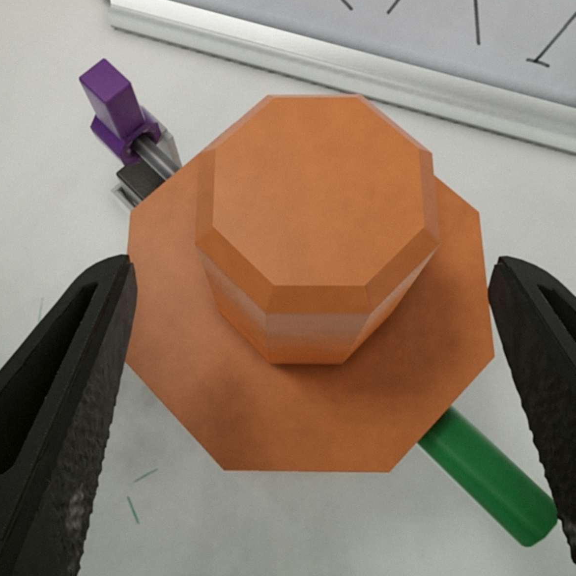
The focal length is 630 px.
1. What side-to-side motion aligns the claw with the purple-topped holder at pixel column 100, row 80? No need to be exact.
6cm to the left
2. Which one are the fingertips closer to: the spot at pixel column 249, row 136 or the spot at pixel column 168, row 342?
the spot at pixel column 249, row 136
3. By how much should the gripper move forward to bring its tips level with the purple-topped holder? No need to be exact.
~9cm
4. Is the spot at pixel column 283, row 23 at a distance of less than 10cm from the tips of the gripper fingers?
nope
